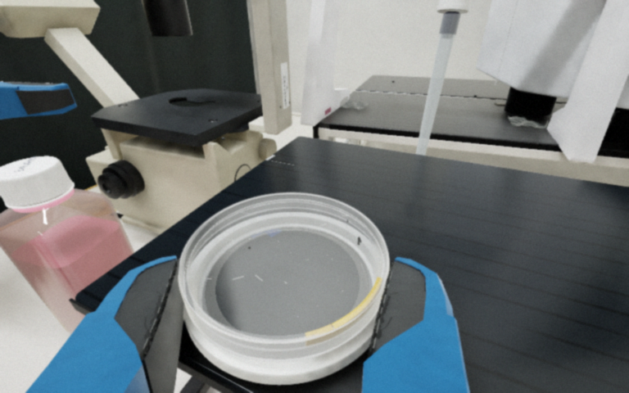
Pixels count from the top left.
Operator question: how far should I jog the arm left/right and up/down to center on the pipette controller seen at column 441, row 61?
Right: 131 millimetres, up: 103 millimetres

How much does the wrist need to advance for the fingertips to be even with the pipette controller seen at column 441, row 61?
186 millimetres

